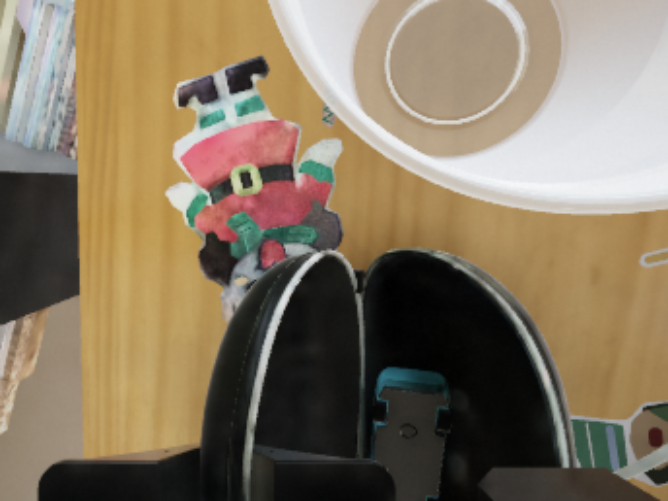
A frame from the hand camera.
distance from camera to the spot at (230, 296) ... 23 cm
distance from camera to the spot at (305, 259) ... 16 cm
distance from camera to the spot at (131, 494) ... 10 cm
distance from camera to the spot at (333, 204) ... 22 cm
